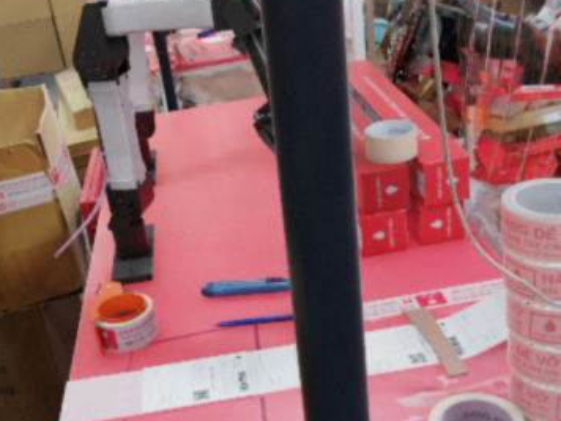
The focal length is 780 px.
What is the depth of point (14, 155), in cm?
170.0
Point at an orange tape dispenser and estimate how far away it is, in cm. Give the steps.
Pixel: (131, 328)
Opposite edges: (91, 322), (154, 308)
Span in pixels = sqrt((154 - 91)^2 + (322 - 308)^2) = 65 px
Real span: about 9.7 cm
Depth = focal length * real span / span in pixels = 780 * 9.7 / 65 = 116.4 cm
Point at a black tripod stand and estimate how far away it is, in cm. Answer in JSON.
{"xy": [317, 204], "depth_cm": 36.0}
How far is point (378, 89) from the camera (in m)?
1.659
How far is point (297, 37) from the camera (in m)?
0.324
